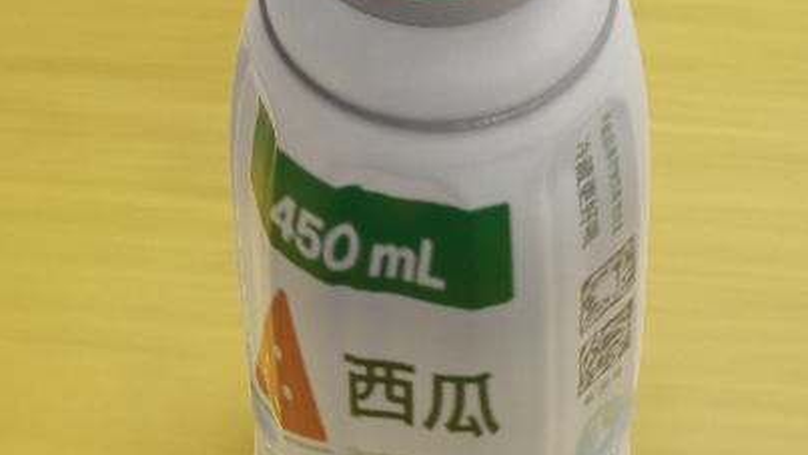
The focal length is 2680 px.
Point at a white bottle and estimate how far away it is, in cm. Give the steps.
Position in the image: (399, 329)
Opposite edges: (230, 179), (649, 179)
Apparent span = 649 − 230 = 419 px
Physical span ≈ 6.2 cm
Depth = focal length × physical span / apparent span = 2680 × 6.2 / 419 = 39.7 cm
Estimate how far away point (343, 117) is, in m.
0.355
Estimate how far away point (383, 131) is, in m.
0.354
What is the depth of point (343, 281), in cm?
37.8
